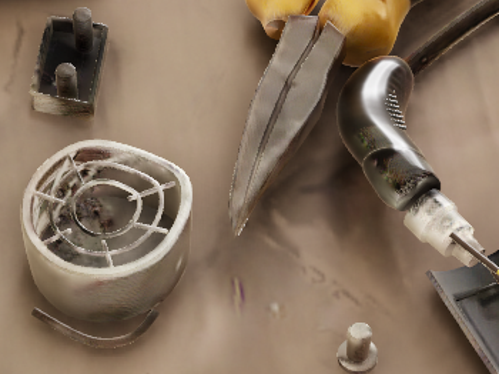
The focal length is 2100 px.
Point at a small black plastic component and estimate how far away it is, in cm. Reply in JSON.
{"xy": [77, 86], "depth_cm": 56.3}
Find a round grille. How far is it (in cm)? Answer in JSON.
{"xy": [127, 197], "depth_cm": 54.1}
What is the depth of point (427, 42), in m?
0.564
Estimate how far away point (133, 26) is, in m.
0.578
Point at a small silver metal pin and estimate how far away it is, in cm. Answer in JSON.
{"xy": [365, 356], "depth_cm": 50.8}
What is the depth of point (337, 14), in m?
0.552
